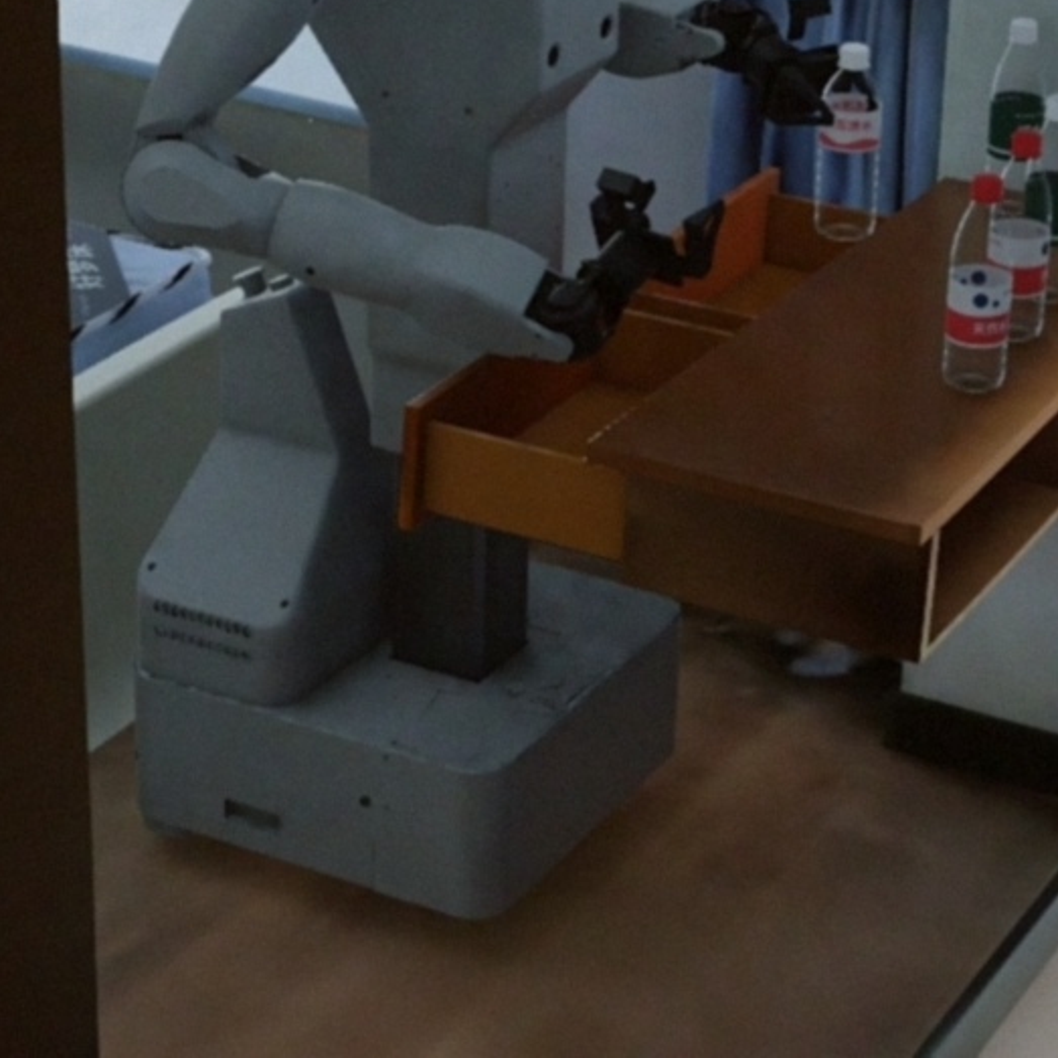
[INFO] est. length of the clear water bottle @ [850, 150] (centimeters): 19
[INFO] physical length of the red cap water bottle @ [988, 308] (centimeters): 20
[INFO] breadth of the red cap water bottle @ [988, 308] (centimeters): 6
